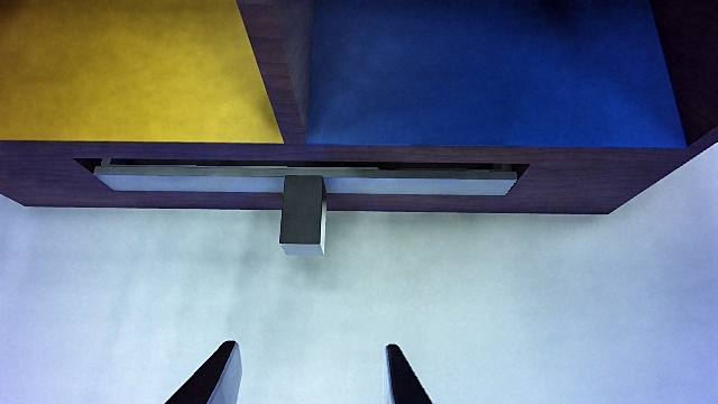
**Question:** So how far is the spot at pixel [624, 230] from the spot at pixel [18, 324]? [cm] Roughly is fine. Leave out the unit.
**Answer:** 22

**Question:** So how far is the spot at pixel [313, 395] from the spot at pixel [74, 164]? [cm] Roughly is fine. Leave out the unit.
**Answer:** 10

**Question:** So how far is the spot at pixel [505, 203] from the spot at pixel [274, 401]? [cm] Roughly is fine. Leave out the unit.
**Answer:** 10

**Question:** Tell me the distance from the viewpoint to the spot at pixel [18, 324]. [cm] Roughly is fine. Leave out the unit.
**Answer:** 16

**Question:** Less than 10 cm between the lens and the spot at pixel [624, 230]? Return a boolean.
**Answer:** false

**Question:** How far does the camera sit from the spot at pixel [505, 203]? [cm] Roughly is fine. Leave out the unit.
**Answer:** 16

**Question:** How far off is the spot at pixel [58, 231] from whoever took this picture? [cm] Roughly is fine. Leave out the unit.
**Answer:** 17

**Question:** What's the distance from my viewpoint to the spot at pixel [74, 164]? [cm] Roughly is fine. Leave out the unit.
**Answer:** 14

